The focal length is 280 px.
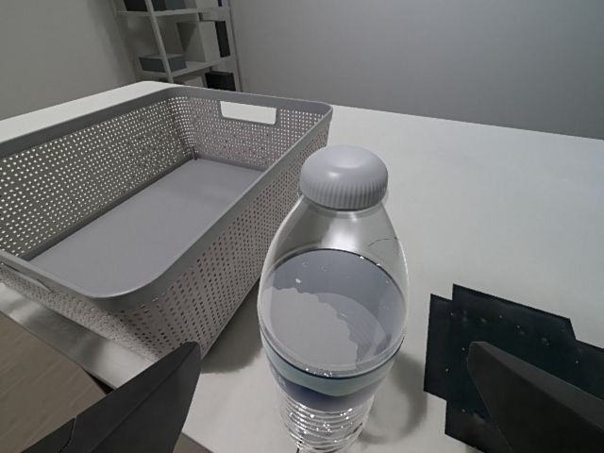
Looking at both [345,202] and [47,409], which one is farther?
[47,409]

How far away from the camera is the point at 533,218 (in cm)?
38.5

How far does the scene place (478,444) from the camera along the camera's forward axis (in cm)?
19.4

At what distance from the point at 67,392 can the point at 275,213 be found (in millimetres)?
1194

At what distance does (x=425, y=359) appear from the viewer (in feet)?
0.785

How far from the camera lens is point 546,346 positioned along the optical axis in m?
0.246

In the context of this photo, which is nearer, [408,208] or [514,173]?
[408,208]

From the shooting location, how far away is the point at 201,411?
21.1 cm

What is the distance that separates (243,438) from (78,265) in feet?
0.883

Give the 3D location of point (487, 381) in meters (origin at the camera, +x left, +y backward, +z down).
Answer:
(-0.054, -0.081, 0.045)

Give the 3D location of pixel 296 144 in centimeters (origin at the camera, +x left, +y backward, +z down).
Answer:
(0.5, -28.0, -8.2)

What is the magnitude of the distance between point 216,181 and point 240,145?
0.245ft

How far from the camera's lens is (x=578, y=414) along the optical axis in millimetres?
57

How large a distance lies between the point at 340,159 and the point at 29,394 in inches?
56.31

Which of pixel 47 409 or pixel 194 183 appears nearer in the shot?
pixel 194 183

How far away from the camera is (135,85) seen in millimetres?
964

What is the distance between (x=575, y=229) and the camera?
366mm
